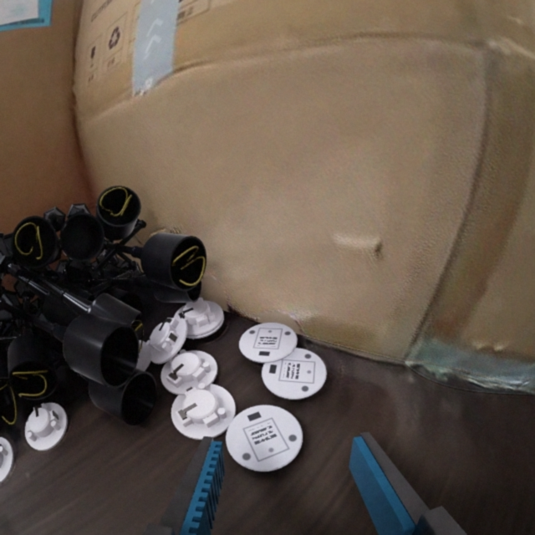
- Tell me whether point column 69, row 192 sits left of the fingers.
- Yep
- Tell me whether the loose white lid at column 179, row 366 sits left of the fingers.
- Yep
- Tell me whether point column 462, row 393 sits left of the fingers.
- Nope
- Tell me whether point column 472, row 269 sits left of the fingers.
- Nope
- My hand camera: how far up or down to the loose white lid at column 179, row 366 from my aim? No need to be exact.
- 1 centimeter up
